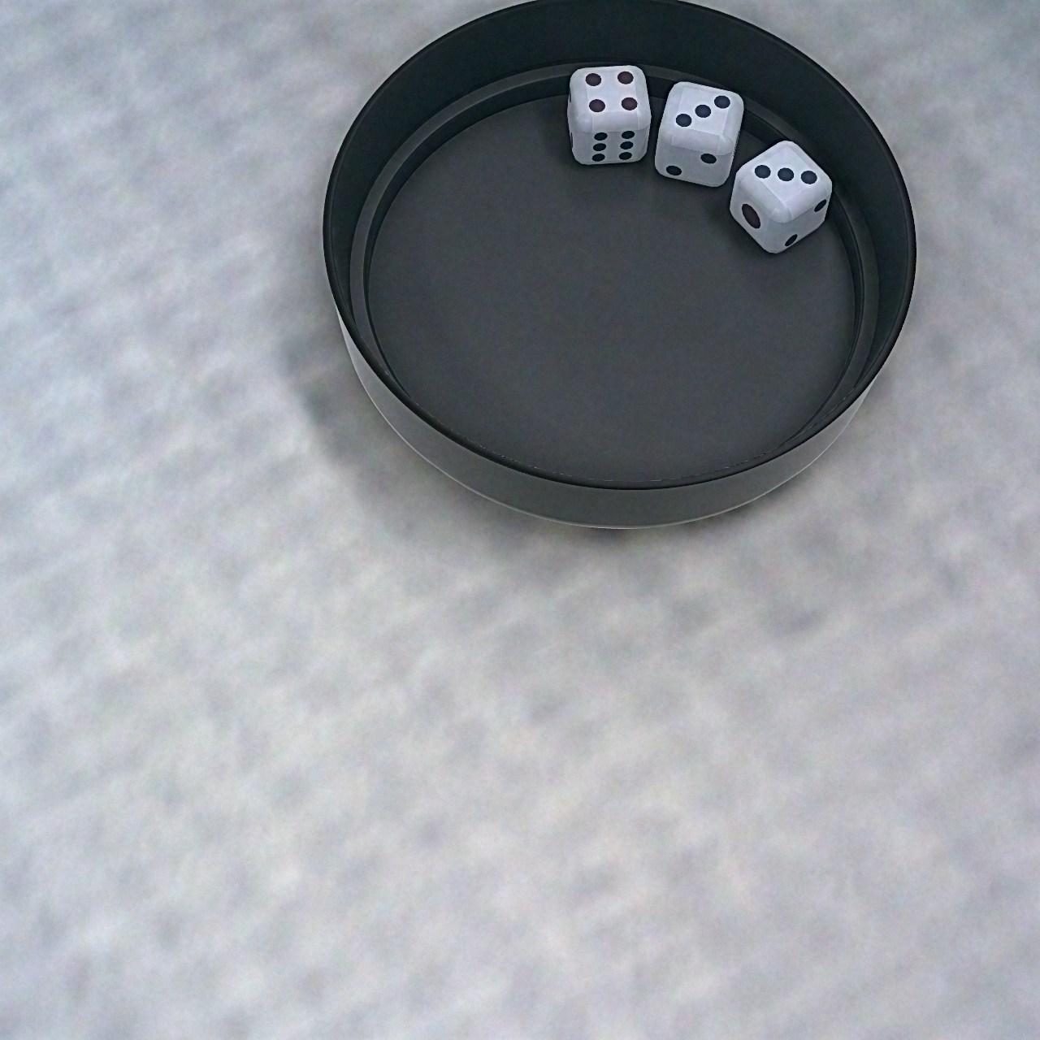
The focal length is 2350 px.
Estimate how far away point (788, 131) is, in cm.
34.8
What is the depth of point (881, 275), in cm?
33.6
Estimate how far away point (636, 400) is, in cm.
33.1
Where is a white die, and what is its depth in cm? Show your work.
Position in the image: (765, 201)
Opposite edges: (745, 230), (815, 163)
Apparent size = sqrt((815 - 745)^2 + (230 - 163)^2) = 97 px
Physical size ≈ 1.4 cm
Depth = focal length * physical size / apparent size = 2350 * 1.4 / 97 = 33.9 cm
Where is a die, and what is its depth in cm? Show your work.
Position in the image: (618, 133)
Opposite edges: (606, 66), (612, 163)
Apparent size = sqrt((612 - 606)^2 + (163 - 66)^2) = 97 px
Physical size ≈ 1.4 cm
Depth = focal length * physical size / apparent size = 2350 * 1.4 / 97 = 33.9 cm
